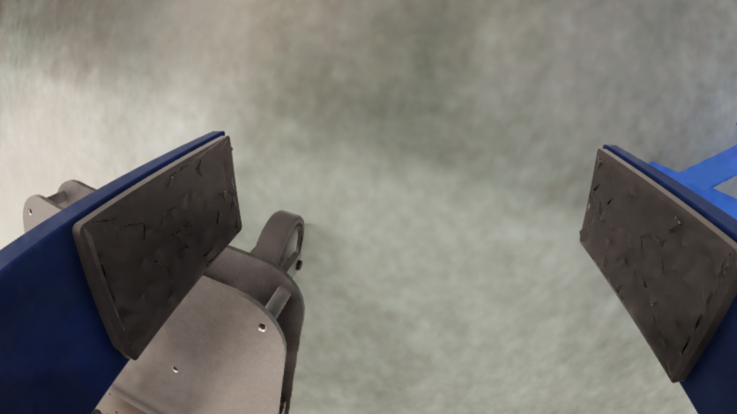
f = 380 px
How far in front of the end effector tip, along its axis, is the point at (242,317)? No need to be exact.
24 cm.
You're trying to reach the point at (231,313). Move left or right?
Left.
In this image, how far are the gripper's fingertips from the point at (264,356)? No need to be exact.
43 cm.
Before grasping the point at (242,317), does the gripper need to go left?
Yes.
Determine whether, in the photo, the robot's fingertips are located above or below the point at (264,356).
Above.
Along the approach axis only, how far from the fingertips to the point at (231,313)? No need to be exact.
24 cm.
